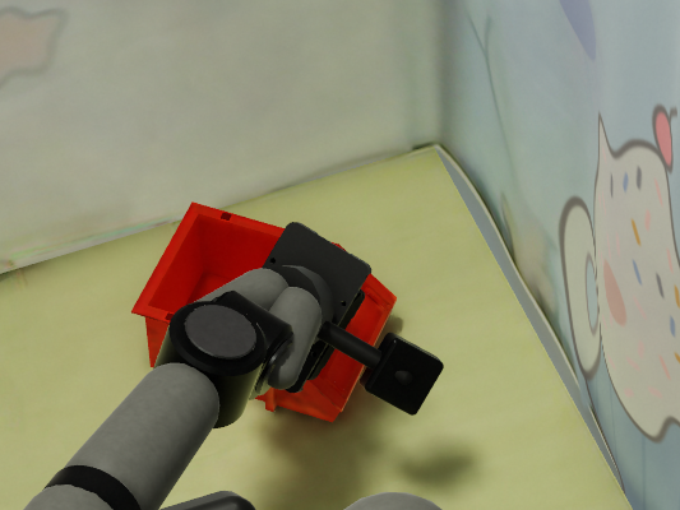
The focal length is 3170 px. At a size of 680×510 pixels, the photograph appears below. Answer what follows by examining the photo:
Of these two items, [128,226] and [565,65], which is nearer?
[565,65]

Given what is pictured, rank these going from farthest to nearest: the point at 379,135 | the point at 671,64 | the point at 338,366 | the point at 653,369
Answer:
the point at 379,135 > the point at 338,366 > the point at 653,369 > the point at 671,64

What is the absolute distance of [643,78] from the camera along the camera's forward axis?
191.0 centimetres

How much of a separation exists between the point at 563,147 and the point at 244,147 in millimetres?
269

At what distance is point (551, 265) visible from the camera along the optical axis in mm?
2287

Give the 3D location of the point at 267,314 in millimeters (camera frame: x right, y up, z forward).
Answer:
(-47, -38, 2047)

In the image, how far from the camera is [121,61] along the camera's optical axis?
2.226m

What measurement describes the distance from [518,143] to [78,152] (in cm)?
31.6

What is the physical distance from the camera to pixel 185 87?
227.3cm

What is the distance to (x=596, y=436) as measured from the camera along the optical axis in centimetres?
226.4

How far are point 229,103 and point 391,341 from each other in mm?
274

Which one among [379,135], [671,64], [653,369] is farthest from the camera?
[379,135]

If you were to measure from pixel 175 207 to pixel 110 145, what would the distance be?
10.0 centimetres

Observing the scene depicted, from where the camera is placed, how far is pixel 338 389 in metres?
2.221

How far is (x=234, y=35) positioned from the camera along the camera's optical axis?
88.73 inches

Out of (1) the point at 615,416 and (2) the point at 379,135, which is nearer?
(1) the point at 615,416

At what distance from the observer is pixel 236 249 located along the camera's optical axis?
229.5 cm

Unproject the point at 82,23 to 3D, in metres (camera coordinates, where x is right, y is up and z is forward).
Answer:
(-0.177, 0.159, 2.178)

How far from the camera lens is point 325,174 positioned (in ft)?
7.892

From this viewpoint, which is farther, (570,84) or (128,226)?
(128,226)

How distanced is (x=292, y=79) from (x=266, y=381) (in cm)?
34.2

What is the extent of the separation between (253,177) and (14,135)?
0.222 m

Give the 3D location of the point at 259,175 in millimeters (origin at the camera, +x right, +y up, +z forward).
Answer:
(-60, 60, 2376)
